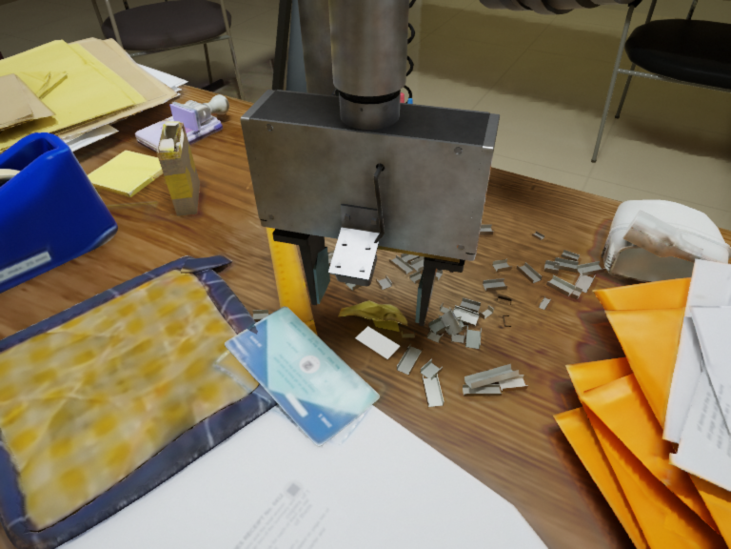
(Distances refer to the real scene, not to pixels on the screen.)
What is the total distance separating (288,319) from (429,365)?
12.5 cm

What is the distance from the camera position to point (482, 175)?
294 millimetres

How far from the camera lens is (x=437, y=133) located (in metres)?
0.294

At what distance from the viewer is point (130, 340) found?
429 mm

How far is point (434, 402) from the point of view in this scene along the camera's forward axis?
392mm

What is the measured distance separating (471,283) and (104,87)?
59.4cm

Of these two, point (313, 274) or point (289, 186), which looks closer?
point (289, 186)

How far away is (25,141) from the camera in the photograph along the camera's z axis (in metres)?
0.498

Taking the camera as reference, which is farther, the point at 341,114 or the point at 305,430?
the point at 305,430

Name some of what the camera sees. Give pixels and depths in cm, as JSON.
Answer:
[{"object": "small brown envelope", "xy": [34, 102], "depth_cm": 67.6}, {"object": "yellow checkered cloth mat", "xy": [115, 360], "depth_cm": 41.4}, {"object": "blue card", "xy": [322, 414], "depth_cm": 38.2}, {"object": "staple strip", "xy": [407, 365], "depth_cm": 41.8}, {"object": "hand stamp", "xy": [217, 106], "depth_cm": 71.8}, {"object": "small crumpled yellow paper", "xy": [368, 310], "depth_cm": 44.1}]

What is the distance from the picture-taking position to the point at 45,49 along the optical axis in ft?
2.767

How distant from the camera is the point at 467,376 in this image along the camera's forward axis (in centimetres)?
40.3

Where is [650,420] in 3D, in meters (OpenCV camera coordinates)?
(0.183, 0.094, 0.331)

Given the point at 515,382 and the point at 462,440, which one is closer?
the point at 462,440

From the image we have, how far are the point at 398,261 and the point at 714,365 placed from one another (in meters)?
0.272

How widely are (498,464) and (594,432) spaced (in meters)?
0.068

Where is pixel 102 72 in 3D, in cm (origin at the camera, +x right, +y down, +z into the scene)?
(-38.9, -29.8, 76.4)

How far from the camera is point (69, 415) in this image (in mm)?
379
